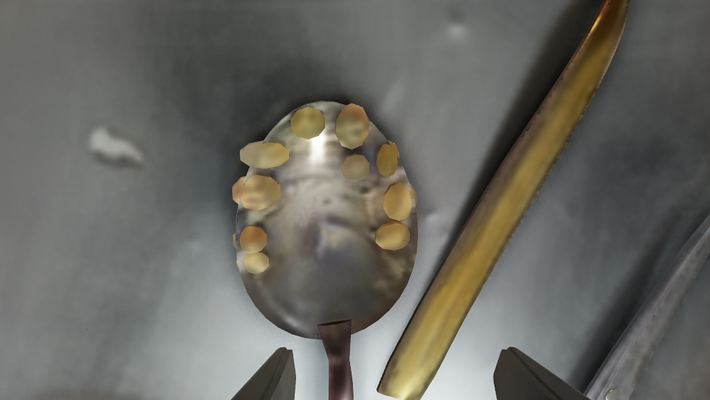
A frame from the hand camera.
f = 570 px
Lateral offset, tool tip to the gold spoon at column 520, row 189? Give it in cm. Number only. Positive means right.
3.7
The steel spoon at column 294, row 228 right of the gripper?
No.
Say whether the point at column 591, row 249 is less than 4 cm from the pincer tips.
No.
I need the approach-axis distance from the fingertips to the steel spoon at column 294, row 228. Give it in cm. Number only.
4.2
What is the distance that the fingertips are from the point at column 280, row 136? Give it in cm. Number only.
5.8
With respect to the gripper, is the point at column 561, row 146 located on the left or on the right?
right
Along the gripper's forward direction, how far do the fingertips have left to the gold spoon at column 520, row 189? Give it in cm. Number only.
5.4
Is the point at column 561, row 146 still farther away than 10 cm along the line the tool tip is pointing?
No.
